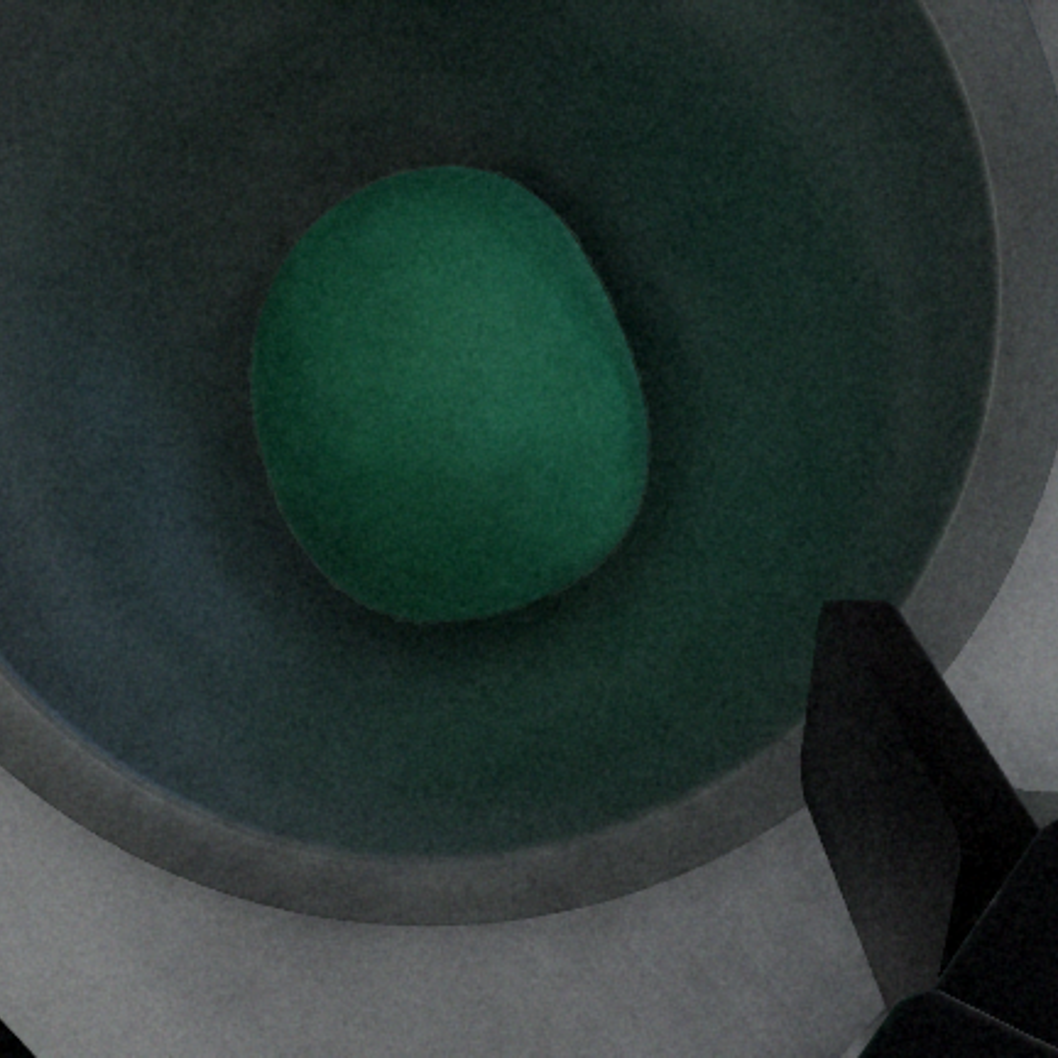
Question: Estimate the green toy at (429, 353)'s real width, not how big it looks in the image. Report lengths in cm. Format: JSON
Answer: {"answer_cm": 5.5}

